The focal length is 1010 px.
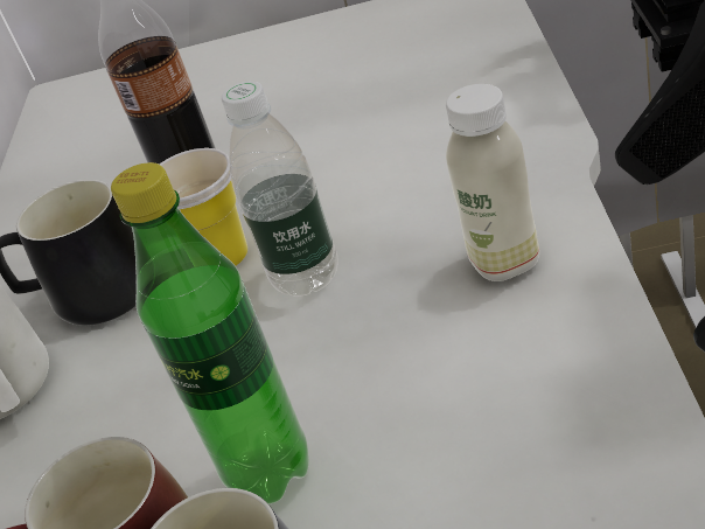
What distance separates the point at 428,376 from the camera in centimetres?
71.3

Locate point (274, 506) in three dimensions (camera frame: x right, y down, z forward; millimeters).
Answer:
(-50, 156, 657)

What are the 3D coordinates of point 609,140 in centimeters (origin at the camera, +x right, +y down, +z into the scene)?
(38.7, -18.6, 151.4)

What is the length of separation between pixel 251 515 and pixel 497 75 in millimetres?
585

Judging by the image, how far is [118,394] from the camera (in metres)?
0.779

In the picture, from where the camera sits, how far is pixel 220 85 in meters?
1.140

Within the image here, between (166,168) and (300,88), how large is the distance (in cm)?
27.7

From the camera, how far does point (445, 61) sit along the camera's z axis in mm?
1060

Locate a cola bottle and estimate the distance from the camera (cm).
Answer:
(135, 58), 82.7 cm

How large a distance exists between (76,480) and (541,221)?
1.346ft

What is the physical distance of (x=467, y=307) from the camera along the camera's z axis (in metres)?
0.759

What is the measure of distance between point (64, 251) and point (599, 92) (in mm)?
911

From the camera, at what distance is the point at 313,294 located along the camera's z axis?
814mm

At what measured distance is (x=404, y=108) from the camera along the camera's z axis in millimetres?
1006

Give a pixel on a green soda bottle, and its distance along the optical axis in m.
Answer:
[251, 422], 0.606 m

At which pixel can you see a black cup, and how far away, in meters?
(70,223), 0.885 meters

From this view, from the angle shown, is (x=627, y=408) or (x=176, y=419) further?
(x=176, y=419)

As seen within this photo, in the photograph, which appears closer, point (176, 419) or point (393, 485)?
point (393, 485)

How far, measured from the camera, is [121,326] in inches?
33.18

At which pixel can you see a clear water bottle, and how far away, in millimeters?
[260, 187], 743 millimeters

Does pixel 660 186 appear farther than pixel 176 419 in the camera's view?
Yes
